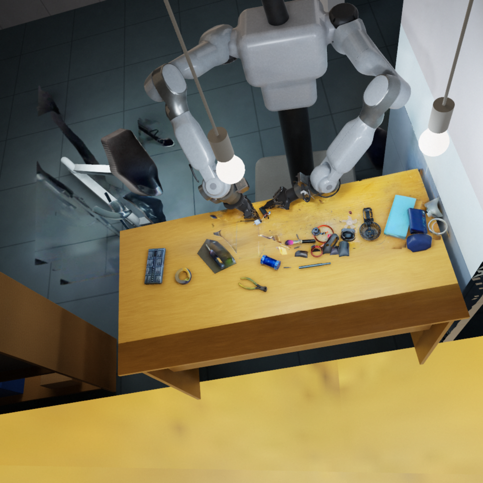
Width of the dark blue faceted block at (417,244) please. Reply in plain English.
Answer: Just about 0.08 m.
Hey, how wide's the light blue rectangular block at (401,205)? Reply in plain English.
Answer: I'd estimate 0.07 m.
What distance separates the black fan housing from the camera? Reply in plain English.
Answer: Estimated at 1.67 m.
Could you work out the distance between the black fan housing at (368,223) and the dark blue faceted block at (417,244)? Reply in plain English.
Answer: About 0.19 m.
